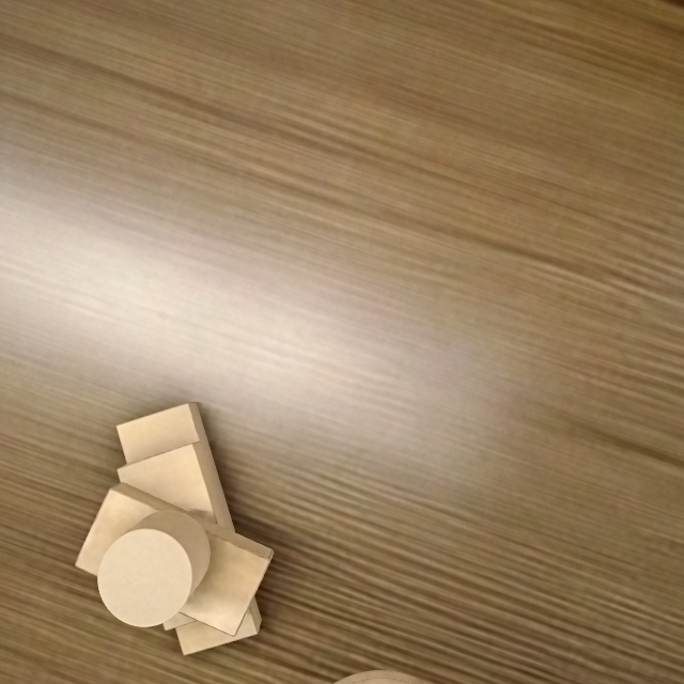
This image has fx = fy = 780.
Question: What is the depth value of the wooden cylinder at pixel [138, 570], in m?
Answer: Approx. 0.234 m

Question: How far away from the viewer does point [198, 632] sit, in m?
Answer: Approx. 0.294 m

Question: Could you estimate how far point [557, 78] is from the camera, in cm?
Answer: Approx. 31.5 cm

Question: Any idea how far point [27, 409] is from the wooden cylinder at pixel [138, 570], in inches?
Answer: Approx. 4.3 in

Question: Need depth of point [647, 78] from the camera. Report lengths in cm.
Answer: Approx. 31.5 cm

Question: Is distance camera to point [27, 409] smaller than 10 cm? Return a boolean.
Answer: False

